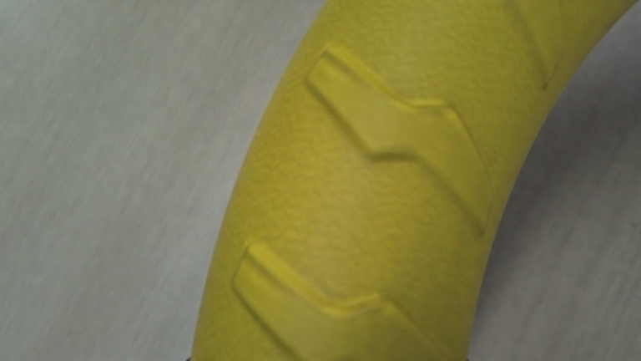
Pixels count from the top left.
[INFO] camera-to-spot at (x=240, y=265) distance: 2.7 in.
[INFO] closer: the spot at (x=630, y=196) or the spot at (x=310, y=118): The spot at (x=310, y=118).
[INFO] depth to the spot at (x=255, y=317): 2.6 in.
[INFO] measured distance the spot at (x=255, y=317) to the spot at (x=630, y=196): 6.1 in.
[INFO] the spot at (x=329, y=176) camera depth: 2.6 in.
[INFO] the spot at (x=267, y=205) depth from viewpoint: 2.7 in.
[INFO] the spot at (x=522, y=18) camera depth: 2.8 in.
